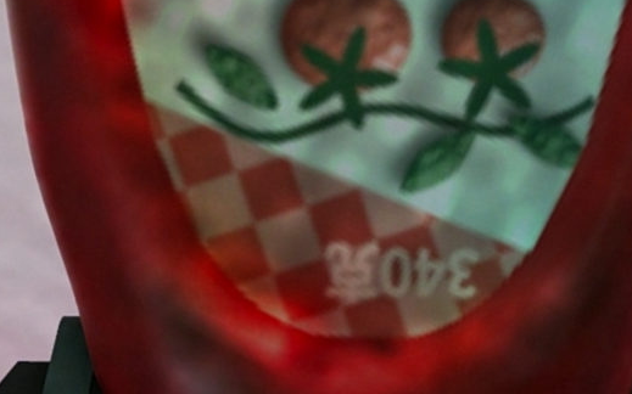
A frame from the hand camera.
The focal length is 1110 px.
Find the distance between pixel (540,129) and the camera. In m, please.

0.107

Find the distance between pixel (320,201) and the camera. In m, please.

0.108

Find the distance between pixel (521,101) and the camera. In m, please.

0.107

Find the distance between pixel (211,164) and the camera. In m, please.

0.108

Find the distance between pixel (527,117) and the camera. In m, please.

0.107

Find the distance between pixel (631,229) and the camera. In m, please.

0.110

